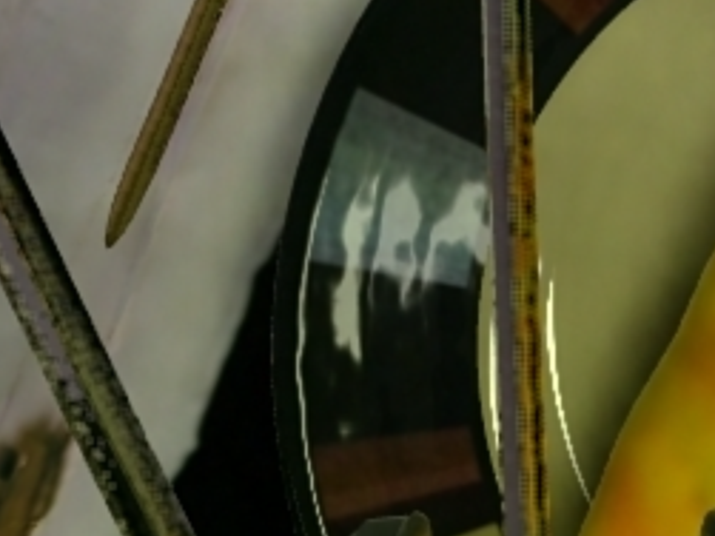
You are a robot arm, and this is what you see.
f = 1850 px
**distance from camera to the metal utensil at (x=183, y=61), in millimeters? Leave out the unit.**
334

**Judging from the image, how far is the metal utensil at (x=183, y=61) from the spot at pixel (x=314, y=243), in millimeters? Leave out the unit.**
49

**Could you estimate how far the spot at pixel (x=465, y=326) is from the camera, in millimeters? Leave out the unit.**
311

**How long would a straight line from the spot at pixel (x=35, y=488) to the spot at pixel (x=212, y=329) be, in millimeters? Leave out the unit.**
40

